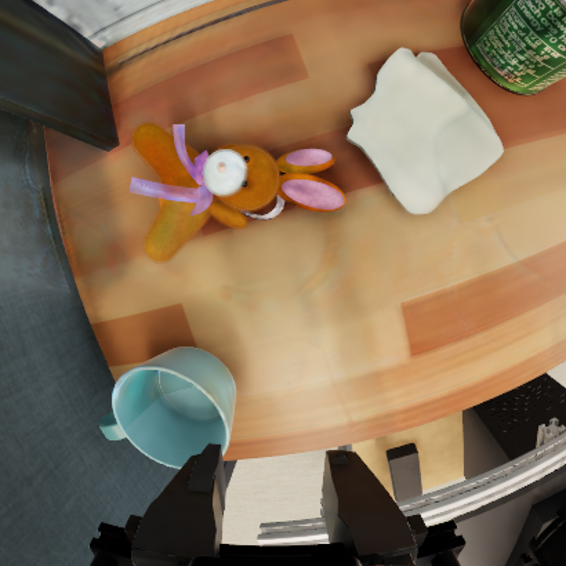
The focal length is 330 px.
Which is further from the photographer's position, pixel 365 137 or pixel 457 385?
pixel 457 385

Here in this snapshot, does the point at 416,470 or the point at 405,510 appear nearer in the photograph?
the point at 405,510

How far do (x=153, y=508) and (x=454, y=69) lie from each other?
0.713 feet

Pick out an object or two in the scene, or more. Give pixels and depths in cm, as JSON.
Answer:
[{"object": "white cloth", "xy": [436, 147], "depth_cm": 13.5}, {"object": "teal cup", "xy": [147, 395], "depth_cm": 16.7}, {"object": "green can", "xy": [505, 31], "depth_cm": 9.0}, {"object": "orange plush bunny", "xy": [251, 188], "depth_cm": 12.3}]

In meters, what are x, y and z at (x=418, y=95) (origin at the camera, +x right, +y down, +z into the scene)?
(0.065, -0.085, 0.128)

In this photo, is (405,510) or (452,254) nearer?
(452,254)

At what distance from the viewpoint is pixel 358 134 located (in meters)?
0.13

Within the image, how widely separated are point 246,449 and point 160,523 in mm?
125

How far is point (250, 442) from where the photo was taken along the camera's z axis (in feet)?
0.60

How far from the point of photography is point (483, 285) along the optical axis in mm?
151

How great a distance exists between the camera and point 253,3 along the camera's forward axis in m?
0.13

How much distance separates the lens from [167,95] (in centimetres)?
14.6

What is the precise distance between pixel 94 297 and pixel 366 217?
158 mm

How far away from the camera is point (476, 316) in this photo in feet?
0.51

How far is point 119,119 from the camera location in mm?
151

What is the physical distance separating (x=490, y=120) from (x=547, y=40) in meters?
0.06

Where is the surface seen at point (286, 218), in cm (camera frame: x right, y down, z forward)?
(0.2, -3.0, 15.4)

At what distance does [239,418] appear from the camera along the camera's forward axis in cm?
18.0
